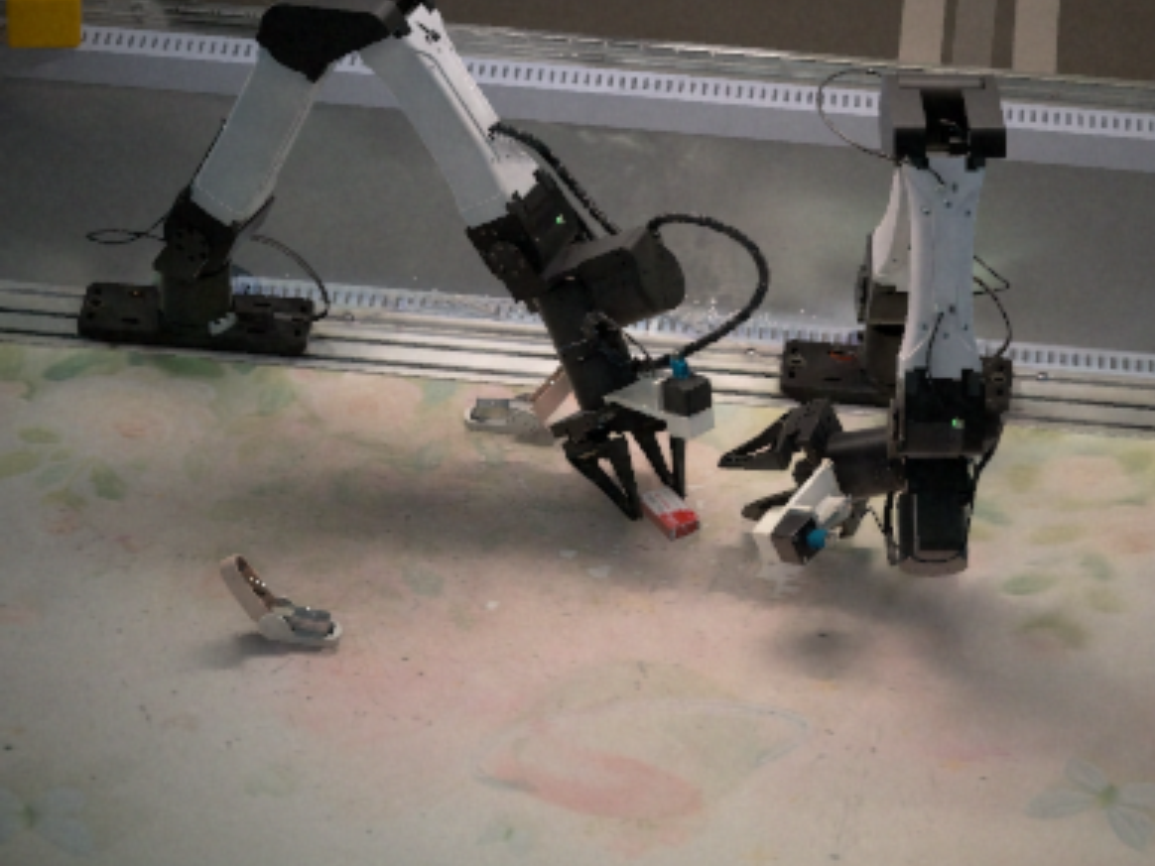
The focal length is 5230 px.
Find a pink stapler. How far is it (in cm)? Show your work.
Location: (278, 614)
Edge pixels: (220, 574), (330, 646)
Size in pixels = √((330 − 220)² + (646 − 574)²) = 131 px
Actual size ≈ 10.6 cm
Distance from the camera = focal length × actual size ÷ size in pixels = 5230 × 10.6 ÷ 131 = 423.2 cm
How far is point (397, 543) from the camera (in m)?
4.321
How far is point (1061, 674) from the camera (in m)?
4.230
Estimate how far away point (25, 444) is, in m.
4.400
